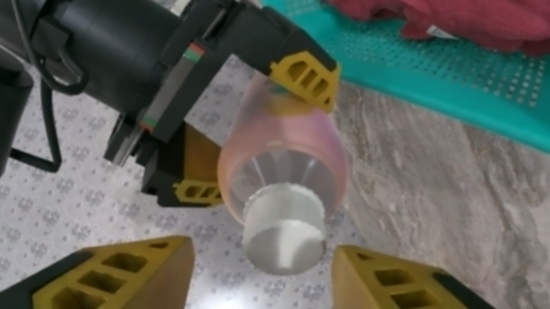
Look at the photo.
**Is the point at <195, 139> right of the gripper or left of it?**
Left.

**Left or right: where is the dark red garment @ <514, 19> relative to the jaws?**
Right.

**I need to line up with the point at <117, 74>. How far sideways?**
2.4 inches left.

**Along the gripper's pointing direction, how far is the fingertip plane from the dark red garment @ <514, 19>?**
2.6 inches.

**Give the vertical distance between the gripper's pointing direction and the dark red garment @ <514, 19> in the hand-mounted camera view.**
3.7 inches up.

**If we only count the gripper's forward direction, how far is the point at <117, 74> from the fingertips?**
1.1 inches.

